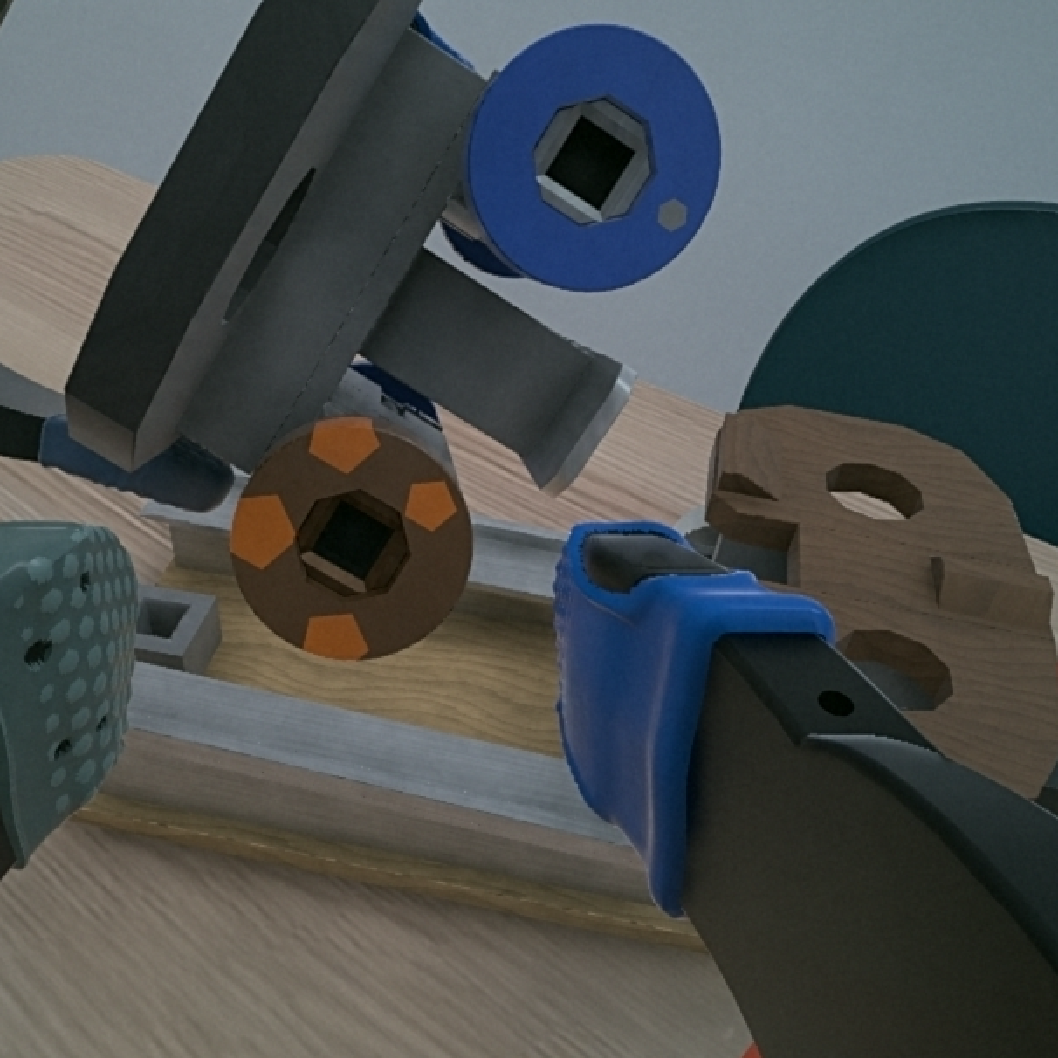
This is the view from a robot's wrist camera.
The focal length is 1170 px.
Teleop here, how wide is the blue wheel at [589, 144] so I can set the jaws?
About 1.3 inches.
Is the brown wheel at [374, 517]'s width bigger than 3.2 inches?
No.
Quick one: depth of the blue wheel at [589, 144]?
About 6.1 inches.
